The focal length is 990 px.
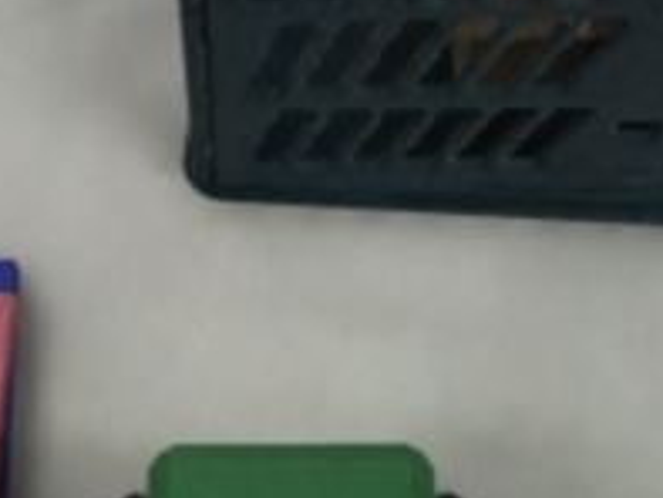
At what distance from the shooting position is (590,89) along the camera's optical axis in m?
0.219

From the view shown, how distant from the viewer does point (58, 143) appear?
26.4 cm

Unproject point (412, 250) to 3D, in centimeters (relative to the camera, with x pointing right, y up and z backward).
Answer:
(2.0, -0.1, -25.1)

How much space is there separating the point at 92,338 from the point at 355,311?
0.064m

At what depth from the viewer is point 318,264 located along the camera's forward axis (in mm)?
249

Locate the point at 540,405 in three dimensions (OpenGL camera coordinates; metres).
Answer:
(0.049, -0.037, -0.232)

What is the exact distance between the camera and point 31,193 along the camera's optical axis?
256 mm

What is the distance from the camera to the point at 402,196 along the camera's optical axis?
0.254m

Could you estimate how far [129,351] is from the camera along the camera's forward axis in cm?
23.5

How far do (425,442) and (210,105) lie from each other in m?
0.092

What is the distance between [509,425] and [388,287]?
0.146 ft

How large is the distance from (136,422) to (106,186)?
0.216 feet

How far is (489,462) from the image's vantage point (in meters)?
0.225

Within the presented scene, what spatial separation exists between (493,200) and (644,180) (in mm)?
36

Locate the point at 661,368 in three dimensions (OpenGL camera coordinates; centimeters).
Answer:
(7.8, -2.9, -23.8)

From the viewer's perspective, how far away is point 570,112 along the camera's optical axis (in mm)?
270

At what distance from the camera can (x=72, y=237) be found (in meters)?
0.250
